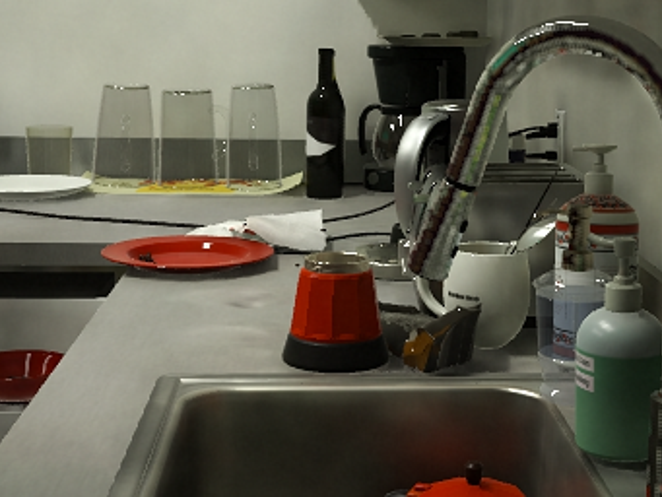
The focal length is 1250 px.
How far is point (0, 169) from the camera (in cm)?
276.2
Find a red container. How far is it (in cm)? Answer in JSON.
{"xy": [338, 282], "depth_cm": 131.7}
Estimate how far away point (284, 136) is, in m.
2.817
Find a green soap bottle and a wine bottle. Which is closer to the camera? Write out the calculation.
Green soap bottle: at (616, 412), depth ≈ 104.1 cm
Wine bottle: at (323, 175), depth ≈ 254.7 cm
Comparison: 104.1 < 254.7
Closer to the camera: green soap bottle
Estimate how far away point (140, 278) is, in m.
1.763
